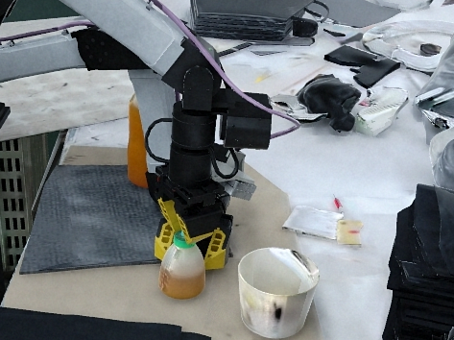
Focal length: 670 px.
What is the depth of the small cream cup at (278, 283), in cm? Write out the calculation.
Physical span ~ 13.1 cm
Opposite edges: (278, 248), (278, 338)
Span in the image = 338 - 248 = 90 px
Distance from the camera = focal length * physical span / span in the image = 670 * 13.1 / 90 = 97.5 cm
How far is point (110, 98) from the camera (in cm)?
160.1
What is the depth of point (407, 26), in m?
2.44
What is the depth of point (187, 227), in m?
0.90
